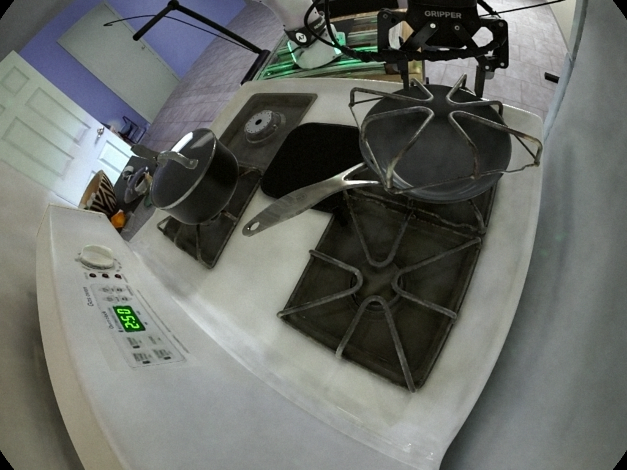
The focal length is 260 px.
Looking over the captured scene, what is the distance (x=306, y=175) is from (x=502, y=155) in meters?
0.312

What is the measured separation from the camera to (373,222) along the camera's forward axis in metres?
0.395

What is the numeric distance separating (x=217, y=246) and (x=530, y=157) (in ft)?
1.922

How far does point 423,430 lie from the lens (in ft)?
0.791

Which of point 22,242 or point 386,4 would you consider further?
point 386,4

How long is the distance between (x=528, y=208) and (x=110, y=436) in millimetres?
481

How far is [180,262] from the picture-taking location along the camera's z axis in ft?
1.638

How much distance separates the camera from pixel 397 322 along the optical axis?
328 millimetres

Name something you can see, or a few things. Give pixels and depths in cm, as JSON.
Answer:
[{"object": "black saucepan", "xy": [226, 176], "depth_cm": 41.6}, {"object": "pot lid", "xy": [187, 155], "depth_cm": 39.7}, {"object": "grate", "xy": [391, 190], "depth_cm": 26.0}]

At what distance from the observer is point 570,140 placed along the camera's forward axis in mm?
231

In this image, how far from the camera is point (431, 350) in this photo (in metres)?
0.284

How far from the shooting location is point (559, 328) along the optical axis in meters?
0.162

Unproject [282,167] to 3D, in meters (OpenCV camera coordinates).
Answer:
(-0.057, -0.125, 0.472)

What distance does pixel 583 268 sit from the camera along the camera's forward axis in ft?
0.503

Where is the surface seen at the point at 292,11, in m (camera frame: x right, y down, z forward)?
(-0.057, -0.600, 0.524)

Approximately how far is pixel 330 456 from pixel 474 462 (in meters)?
0.197

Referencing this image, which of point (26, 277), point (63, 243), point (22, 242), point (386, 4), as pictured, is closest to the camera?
point (63, 243)

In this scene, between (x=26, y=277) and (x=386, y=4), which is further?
(x=386, y=4)
